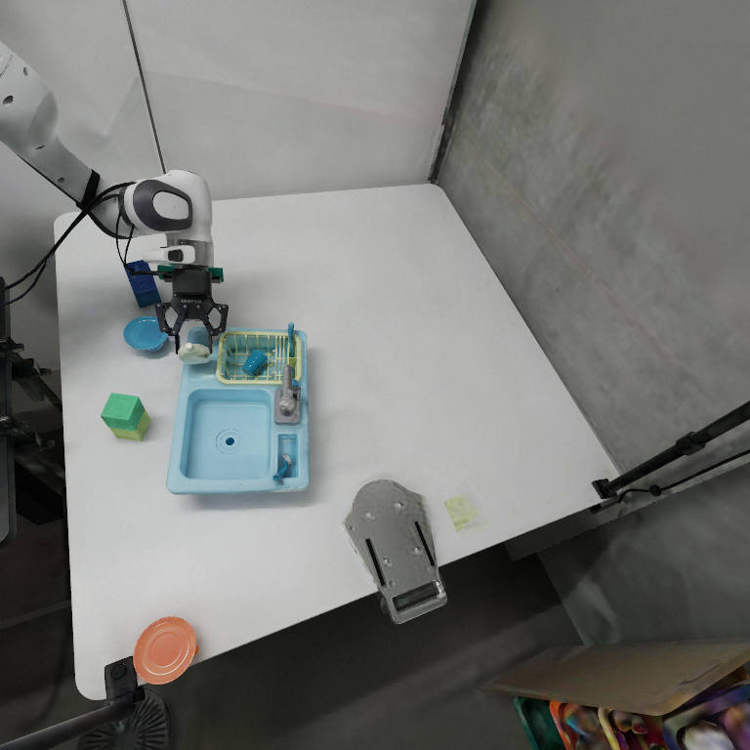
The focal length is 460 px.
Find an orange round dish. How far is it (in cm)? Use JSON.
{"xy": [152, 651], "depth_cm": 76.4}
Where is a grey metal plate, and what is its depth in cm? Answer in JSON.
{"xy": [406, 557], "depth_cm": 93.7}
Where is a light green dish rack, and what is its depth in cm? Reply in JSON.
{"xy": [291, 361], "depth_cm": 106.1}
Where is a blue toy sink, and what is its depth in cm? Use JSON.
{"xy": [229, 448], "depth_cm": 97.8}
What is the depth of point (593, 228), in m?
1.08
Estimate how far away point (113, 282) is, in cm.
119.3
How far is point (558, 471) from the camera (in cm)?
113.0
